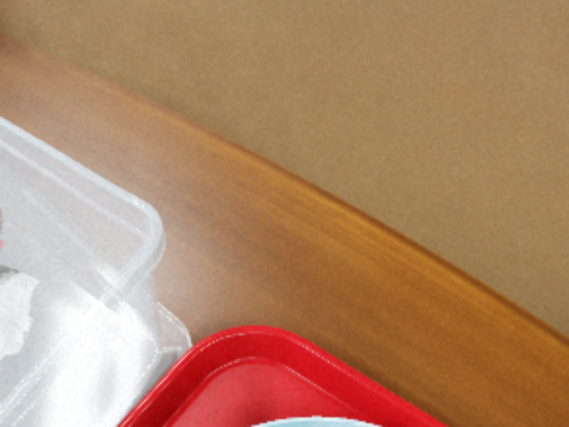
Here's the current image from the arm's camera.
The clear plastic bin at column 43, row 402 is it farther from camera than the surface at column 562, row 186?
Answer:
nope
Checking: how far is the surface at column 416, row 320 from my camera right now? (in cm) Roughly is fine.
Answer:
It's about 28 cm away.
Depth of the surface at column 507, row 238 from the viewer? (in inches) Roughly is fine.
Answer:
Close to 11 in.
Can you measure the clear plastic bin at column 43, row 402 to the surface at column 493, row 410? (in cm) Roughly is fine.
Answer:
It's about 24 cm.
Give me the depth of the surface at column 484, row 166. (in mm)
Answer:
It's 259 mm away.
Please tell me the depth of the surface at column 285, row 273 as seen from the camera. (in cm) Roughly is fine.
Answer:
Depth: 30 cm.
